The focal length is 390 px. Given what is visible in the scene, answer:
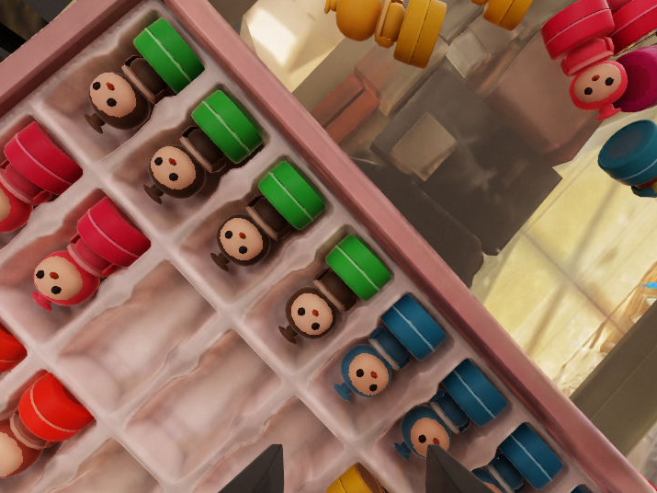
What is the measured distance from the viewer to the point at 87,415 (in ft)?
0.436

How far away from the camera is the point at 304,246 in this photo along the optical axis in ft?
0.442

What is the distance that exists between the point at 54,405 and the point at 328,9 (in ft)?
0.531

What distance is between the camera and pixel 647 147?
0.133 metres

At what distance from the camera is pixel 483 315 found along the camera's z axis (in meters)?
0.131

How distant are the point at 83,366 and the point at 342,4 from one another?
15.5cm

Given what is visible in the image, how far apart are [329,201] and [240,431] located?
0.084 m

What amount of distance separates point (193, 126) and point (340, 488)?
13.4 centimetres

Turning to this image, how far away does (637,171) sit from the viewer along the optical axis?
13.8 centimetres

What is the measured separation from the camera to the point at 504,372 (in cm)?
13.5

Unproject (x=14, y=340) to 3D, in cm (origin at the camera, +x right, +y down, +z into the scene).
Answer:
(-10.1, 3.1, 13.2)

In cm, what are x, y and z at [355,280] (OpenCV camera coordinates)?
(0.9, 1.1, 12.9)

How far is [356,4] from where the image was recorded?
0.136 m

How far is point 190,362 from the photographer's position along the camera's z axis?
13.4 cm
